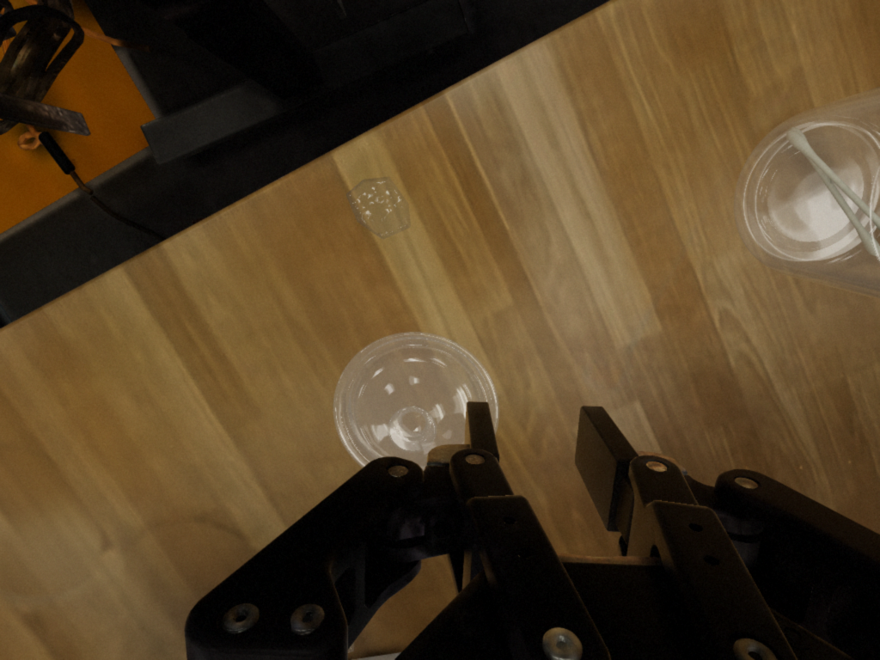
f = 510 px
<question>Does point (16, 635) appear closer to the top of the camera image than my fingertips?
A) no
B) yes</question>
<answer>A</answer>
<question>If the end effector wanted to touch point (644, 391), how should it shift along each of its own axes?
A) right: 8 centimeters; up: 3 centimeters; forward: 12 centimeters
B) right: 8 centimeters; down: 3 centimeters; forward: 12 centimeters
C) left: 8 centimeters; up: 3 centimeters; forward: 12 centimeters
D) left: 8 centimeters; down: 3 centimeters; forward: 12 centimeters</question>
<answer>B</answer>
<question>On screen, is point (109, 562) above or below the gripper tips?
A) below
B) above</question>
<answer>A</answer>
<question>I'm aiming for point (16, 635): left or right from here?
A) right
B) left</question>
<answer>B</answer>
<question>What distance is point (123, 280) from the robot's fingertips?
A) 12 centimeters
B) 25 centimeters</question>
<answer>B</answer>
